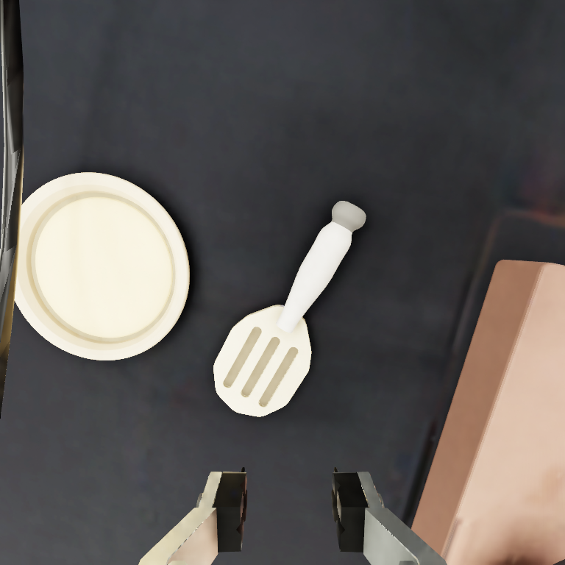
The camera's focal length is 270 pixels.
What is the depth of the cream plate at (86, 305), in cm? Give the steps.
Actual span ≈ 12.8 cm
Edge pixels: (96, 359), (110, 175)
Apparent span = √((110 - 96)² + (359 - 175)²) = 185 px
Depth = focal length × actual span / apparent span = 270 × 12.8 / 185 = 18.7 cm
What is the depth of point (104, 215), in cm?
18.9
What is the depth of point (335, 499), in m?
0.107
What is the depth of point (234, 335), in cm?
19.5
